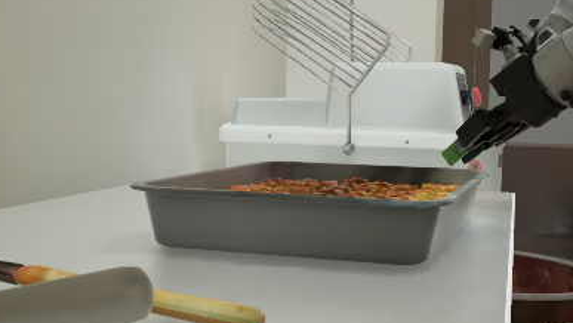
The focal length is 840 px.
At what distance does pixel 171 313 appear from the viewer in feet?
1.565

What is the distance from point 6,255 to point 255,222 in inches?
8.14

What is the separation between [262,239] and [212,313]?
0.798 ft

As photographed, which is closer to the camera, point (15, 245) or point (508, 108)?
point (15, 245)

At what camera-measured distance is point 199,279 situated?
2.031 ft

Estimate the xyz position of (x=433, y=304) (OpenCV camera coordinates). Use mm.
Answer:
(97, 95, 551)

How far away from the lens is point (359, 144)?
1.559m

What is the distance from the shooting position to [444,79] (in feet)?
5.014

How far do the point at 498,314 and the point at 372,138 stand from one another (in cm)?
103.5

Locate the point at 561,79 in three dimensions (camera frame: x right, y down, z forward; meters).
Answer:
(0.345, -0.103, 1.045)

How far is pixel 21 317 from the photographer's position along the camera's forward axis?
1.165ft

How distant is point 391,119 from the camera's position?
5.121 ft

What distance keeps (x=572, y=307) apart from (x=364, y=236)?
0.944m

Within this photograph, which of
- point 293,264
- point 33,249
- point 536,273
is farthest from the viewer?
point 536,273

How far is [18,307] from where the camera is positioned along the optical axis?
0.356 m

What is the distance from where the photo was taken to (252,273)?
64.4 cm

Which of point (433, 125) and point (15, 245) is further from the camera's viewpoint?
point (433, 125)
